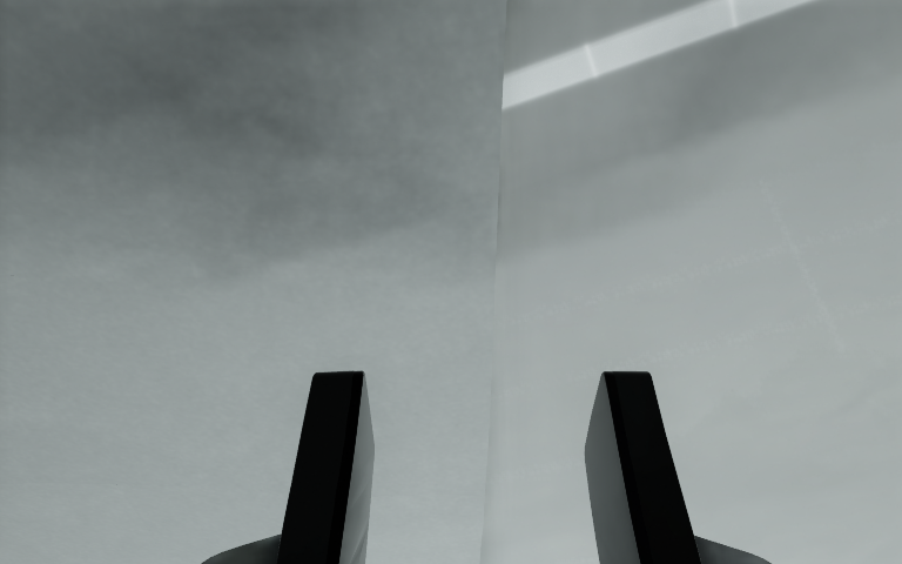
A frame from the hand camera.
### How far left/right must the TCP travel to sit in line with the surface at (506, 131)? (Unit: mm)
4mm right

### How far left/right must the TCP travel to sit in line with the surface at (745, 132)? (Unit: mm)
41mm right

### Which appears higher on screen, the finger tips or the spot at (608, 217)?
the spot at (608, 217)

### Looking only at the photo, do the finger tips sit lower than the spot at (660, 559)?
no

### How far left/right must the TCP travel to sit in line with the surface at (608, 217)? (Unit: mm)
23mm right

